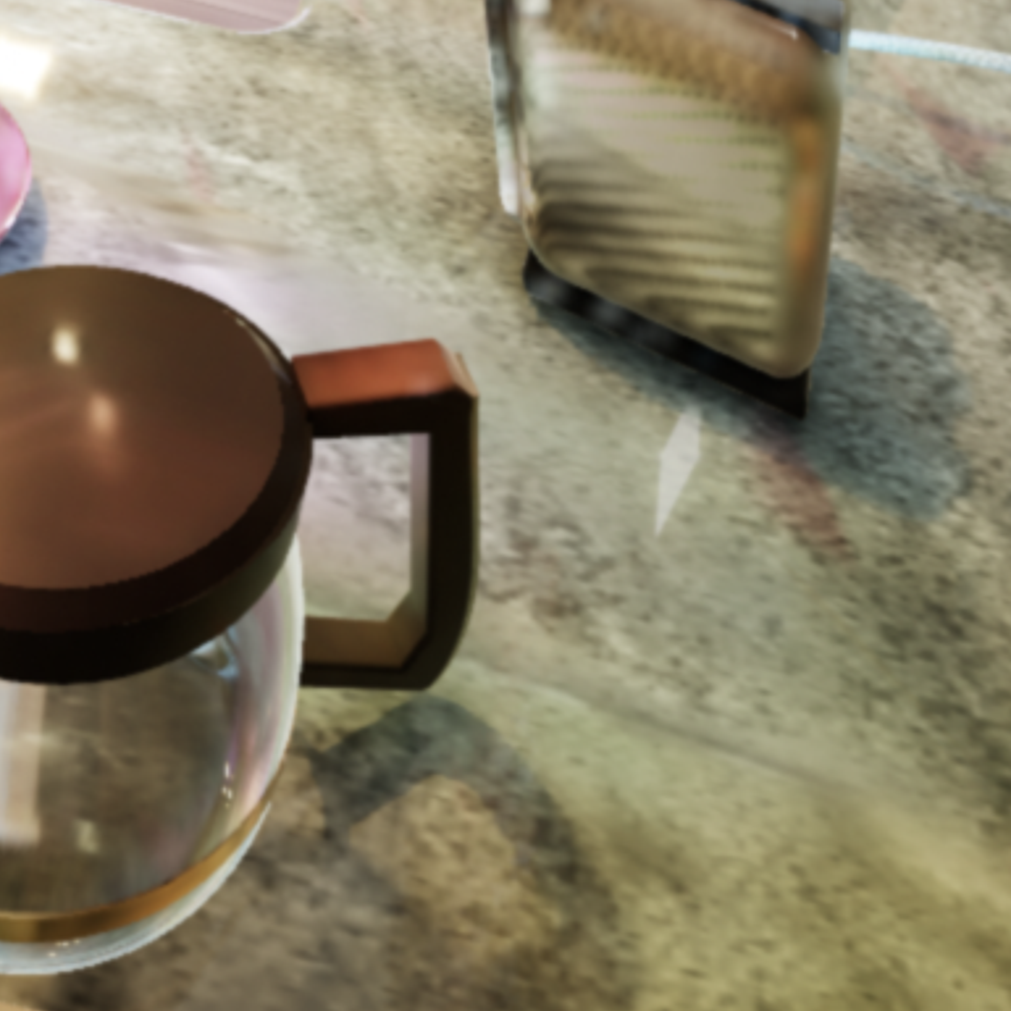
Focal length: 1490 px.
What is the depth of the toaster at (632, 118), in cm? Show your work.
Real span ≈ 14.6 cm
Opposite edges: (494, 106), (839, 138)
Span in pixels = √((839 - 494)² + (138 - 106)²) = 346 px
Distance = focal length × real span / span in pixels = 1490 × 14.6 / 346 = 62.9 cm
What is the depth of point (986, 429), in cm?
71.1
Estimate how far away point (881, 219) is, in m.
0.81
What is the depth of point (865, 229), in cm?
79.8
